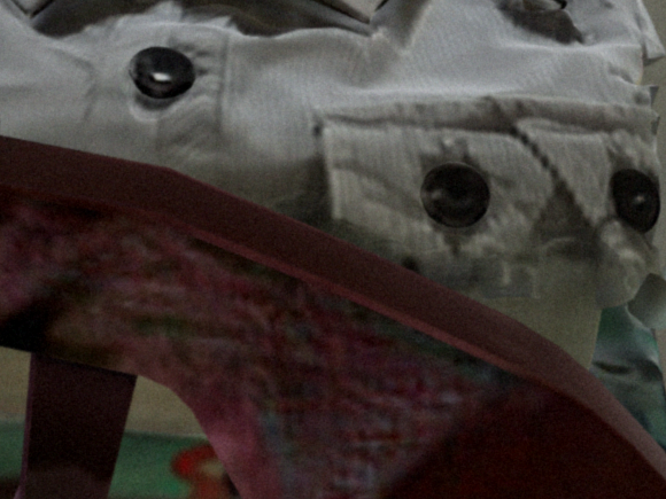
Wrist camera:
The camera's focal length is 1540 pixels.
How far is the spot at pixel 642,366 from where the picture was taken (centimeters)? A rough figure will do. It's 36 cm away.
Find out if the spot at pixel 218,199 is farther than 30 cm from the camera Nope.
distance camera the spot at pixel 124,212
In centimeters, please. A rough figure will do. About 13 cm from the camera.
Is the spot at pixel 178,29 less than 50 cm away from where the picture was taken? Yep.
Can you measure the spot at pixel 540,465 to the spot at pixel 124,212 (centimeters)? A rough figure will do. It's about 4 cm.
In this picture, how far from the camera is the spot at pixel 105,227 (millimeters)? Maybe 133 mm.
